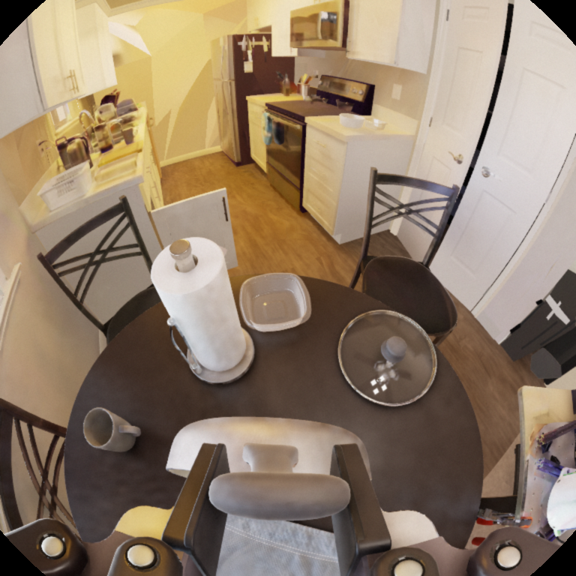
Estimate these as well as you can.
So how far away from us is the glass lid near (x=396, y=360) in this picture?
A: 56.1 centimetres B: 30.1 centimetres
A: 56.1 centimetres
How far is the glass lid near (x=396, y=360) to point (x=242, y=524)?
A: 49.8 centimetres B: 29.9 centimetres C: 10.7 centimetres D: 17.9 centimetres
A: 49.8 centimetres
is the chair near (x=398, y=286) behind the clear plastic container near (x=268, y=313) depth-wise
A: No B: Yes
B: Yes
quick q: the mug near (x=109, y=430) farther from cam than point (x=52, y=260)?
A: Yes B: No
B: No
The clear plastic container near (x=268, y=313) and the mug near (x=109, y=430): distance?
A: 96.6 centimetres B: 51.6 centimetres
B: 51.6 centimetres
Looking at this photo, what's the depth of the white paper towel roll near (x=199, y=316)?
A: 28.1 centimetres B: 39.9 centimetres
B: 39.9 centimetres
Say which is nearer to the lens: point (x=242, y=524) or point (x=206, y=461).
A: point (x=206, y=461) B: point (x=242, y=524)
A: point (x=206, y=461)
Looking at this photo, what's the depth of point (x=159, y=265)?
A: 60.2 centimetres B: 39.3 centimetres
B: 39.3 centimetres
